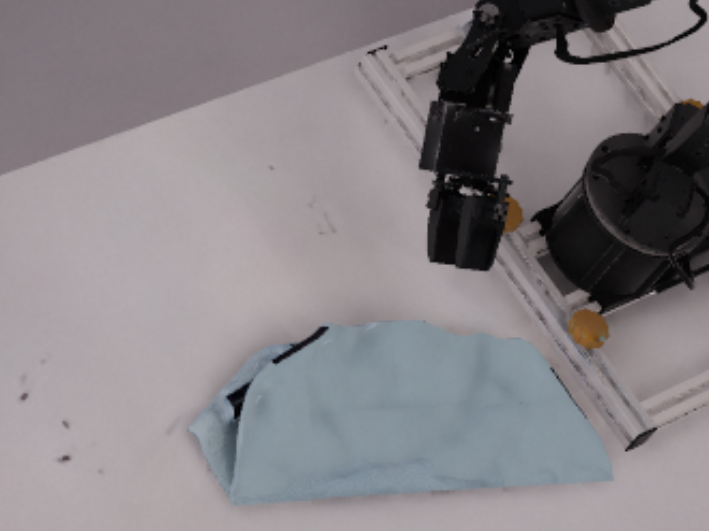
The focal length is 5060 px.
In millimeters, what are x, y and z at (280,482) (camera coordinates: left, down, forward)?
(49, 144, 3366)

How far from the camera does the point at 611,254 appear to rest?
353.5 cm

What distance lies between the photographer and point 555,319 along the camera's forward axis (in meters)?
3.542

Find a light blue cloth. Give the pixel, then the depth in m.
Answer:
[407, 383], 3.447 m

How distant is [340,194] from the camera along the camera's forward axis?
11.636 feet

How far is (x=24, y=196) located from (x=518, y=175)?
40.5cm

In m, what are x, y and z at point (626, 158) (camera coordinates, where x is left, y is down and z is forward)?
(-0.191, -0.076, 3.554)

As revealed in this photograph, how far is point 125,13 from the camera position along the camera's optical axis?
15.034ft

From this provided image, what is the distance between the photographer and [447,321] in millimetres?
3524

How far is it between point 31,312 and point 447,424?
0.304 m

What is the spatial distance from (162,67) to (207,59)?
2.01 inches

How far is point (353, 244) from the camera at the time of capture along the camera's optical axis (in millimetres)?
3525

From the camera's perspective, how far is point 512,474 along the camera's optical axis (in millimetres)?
3462

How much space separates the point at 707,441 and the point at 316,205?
32.4 cm

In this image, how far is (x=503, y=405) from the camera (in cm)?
348.1
